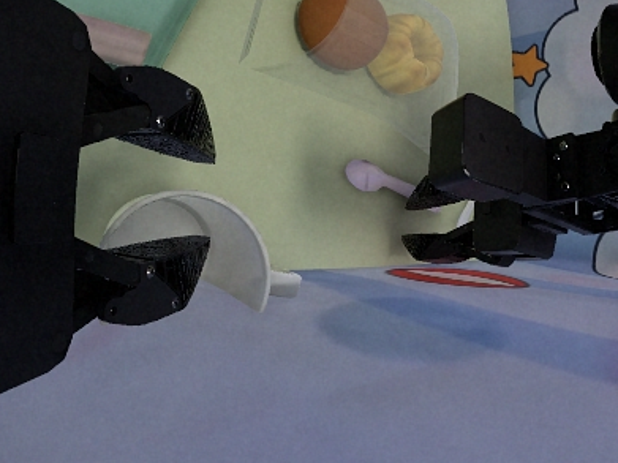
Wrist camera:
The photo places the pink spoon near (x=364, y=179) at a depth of 37 centimeters.
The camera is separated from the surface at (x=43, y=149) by 6 centimeters.
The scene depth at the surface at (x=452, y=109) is 17 centimeters.
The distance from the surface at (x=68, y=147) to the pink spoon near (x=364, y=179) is 32 centimeters.
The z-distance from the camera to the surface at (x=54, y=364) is 7 centimeters.
